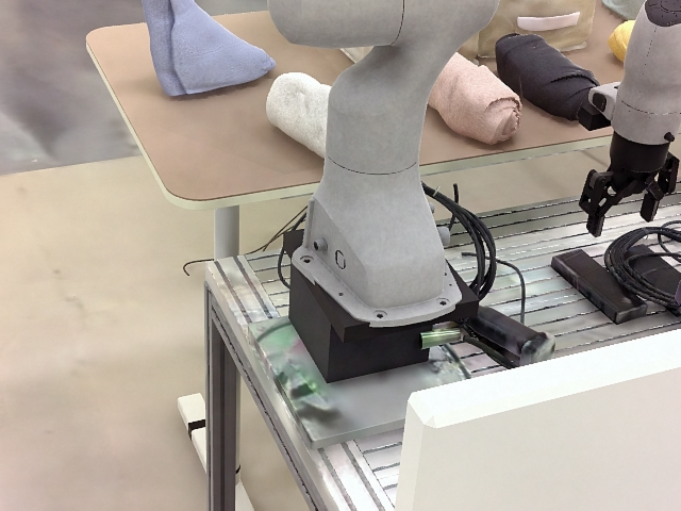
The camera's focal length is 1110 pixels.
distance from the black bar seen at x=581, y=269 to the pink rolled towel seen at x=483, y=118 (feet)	0.9
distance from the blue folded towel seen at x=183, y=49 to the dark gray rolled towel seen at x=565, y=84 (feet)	1.9
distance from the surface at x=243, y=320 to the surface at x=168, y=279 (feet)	4.5
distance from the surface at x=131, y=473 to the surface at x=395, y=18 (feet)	4.7
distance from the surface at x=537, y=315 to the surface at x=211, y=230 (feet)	5.4
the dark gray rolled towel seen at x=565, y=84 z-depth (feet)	5.6
